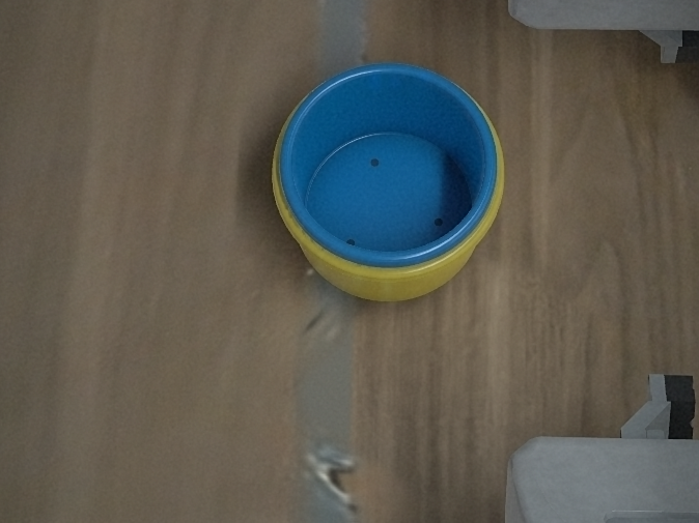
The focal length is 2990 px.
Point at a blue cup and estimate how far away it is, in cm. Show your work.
Pixel: (417, 174)
Endpoints: (279, 165), (496, 165)
Apparent size = 496 − 279 = 217 px
Real size ≈ 7.6 cm
Distance = focal length × real size ÷ apparent size = 2990 × 7.6 ÷ 217 = 104.7 cm
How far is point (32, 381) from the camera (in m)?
1.07
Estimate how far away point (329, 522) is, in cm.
104.8
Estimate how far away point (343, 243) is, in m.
1.03
